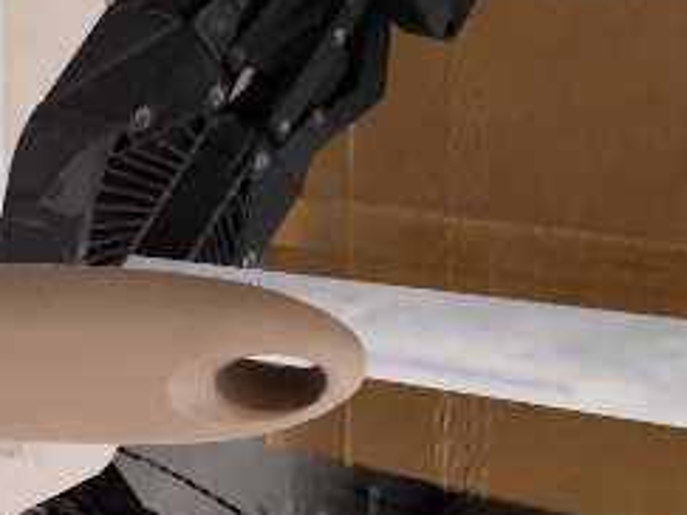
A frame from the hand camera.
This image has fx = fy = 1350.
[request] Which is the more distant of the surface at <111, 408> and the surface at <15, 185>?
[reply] the surface at <15, 185>
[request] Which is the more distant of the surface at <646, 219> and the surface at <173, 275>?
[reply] the surface at <646, 219>
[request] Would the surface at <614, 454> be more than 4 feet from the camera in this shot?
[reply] yep
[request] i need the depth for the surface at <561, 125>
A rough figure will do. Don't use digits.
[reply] six feet
